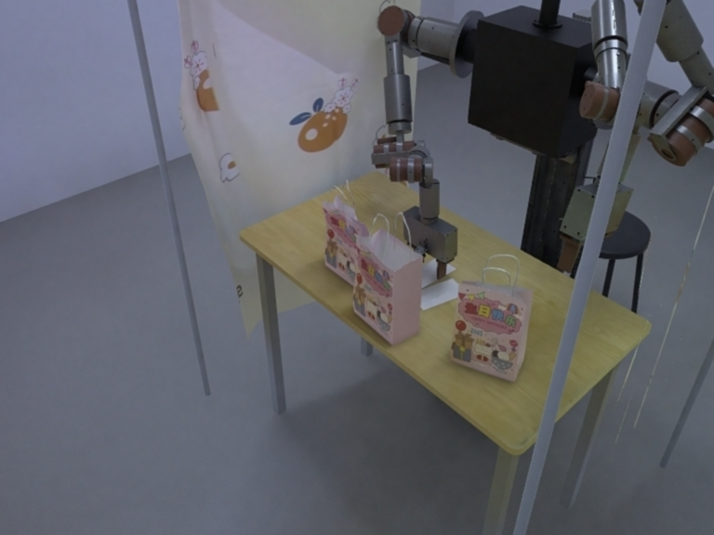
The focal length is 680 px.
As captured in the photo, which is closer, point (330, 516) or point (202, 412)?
point (330, 516)

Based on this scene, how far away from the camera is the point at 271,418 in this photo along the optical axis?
2338 millimetres

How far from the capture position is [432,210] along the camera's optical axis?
5.225 feet

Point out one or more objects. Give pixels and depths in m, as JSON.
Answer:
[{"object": "pink paper bag", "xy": [344, 237], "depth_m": 1.684}]

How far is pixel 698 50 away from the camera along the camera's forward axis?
1.31 m

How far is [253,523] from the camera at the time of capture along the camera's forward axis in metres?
2.02

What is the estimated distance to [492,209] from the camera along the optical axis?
342.6cm

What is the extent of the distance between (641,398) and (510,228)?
44.31 inches

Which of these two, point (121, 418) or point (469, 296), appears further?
point (121, 418)

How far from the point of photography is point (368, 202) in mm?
2068

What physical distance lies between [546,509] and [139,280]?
1.90 m

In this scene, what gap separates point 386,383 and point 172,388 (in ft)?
2.55

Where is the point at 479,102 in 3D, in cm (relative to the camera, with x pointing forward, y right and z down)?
(177.4, 32.1, -43.3)

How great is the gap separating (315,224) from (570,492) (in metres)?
1.10

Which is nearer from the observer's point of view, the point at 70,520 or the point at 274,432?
the point at 70,520

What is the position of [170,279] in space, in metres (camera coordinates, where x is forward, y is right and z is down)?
(2.967, -0.818, 0.051)

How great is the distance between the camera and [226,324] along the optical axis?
2.73 m

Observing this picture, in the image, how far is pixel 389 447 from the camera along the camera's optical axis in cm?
224.0
